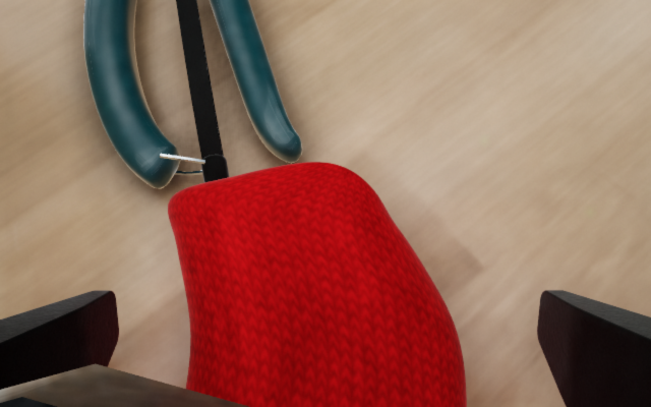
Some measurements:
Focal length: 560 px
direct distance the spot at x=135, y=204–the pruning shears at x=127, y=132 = 0.8 in.
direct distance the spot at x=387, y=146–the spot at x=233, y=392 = 3.8 in.
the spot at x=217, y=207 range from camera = 4.1 in.
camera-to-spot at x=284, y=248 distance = 3.8 in.
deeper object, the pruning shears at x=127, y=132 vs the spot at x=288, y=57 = The spot at x=288, y=57.
